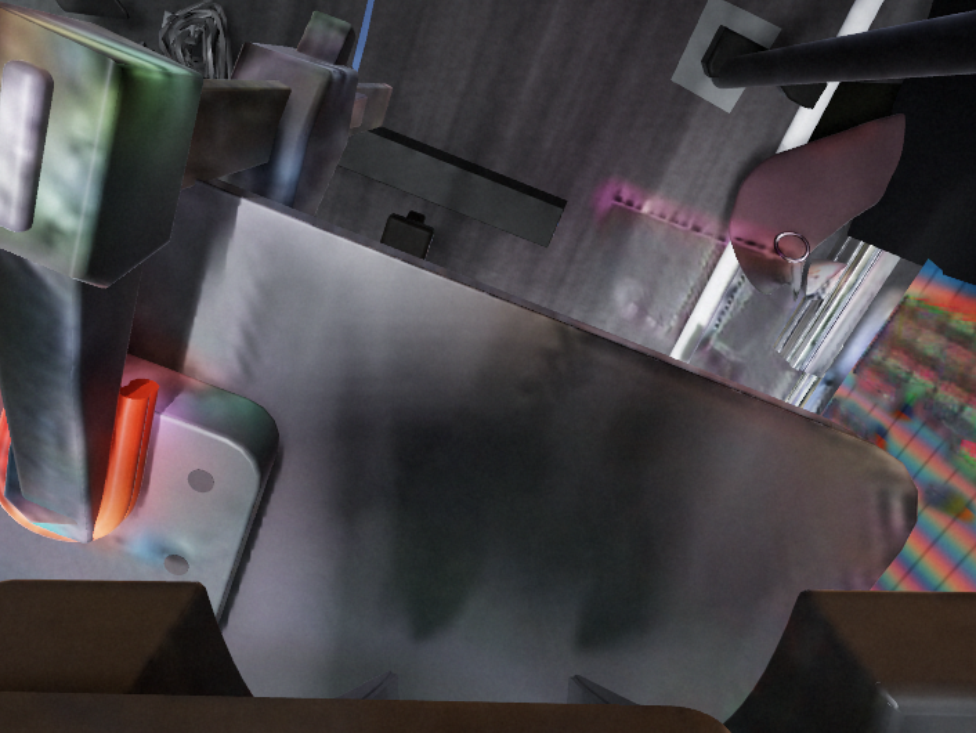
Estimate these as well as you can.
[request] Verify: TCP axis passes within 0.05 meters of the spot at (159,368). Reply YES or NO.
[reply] NO.
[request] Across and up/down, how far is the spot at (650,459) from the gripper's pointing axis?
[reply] 0.037 meters to the right, 0.055 meters up.
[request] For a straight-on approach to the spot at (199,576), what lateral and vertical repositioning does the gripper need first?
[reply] 0.067 meters to the left, 0.027 meters up.
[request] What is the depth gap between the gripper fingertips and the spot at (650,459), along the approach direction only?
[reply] 0.014 meters.
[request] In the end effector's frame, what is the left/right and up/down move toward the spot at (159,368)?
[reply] 0.074 meters to the left, 0.075 meters up.
